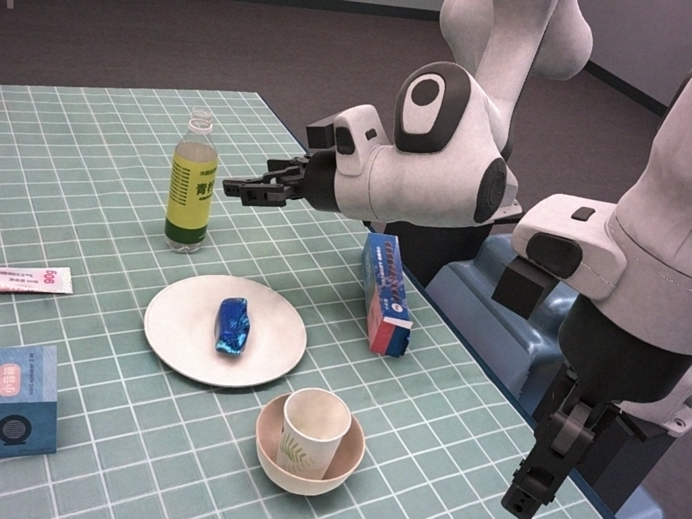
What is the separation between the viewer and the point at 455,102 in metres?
0.72

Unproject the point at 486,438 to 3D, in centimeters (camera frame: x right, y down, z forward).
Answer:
(17.3, 22.2, 84.8)

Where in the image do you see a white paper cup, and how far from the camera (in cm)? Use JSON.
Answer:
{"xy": [312, 442], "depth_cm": 67.2}

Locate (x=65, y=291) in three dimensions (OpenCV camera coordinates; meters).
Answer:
(-0.356, 0.041, 0.869)

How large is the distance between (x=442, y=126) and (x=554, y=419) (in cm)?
39.3

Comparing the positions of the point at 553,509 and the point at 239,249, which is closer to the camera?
the point at 553,509

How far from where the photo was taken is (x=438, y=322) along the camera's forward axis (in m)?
1.01

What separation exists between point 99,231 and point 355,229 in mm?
411

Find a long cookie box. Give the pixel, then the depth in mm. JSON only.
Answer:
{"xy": [386, 258], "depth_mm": 1024}

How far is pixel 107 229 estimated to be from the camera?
998mm

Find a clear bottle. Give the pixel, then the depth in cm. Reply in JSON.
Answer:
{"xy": [199, 172], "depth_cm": 91.5}

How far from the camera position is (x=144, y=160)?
3.849 feet

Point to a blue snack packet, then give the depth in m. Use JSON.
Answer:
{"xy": [231, 311], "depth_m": 0.864}

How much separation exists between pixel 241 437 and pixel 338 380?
0.16 meters

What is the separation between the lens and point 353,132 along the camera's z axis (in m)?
0.75

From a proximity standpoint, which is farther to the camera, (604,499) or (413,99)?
(604,499)

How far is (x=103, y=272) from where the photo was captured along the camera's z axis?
0.92 m

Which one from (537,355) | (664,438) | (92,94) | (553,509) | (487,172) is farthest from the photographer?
(92,94)

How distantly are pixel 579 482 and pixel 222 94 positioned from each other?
1.04m

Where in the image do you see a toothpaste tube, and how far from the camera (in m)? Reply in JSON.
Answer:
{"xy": [60, 275], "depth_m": 0.889}

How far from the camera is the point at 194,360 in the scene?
822mm

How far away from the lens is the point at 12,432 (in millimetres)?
650
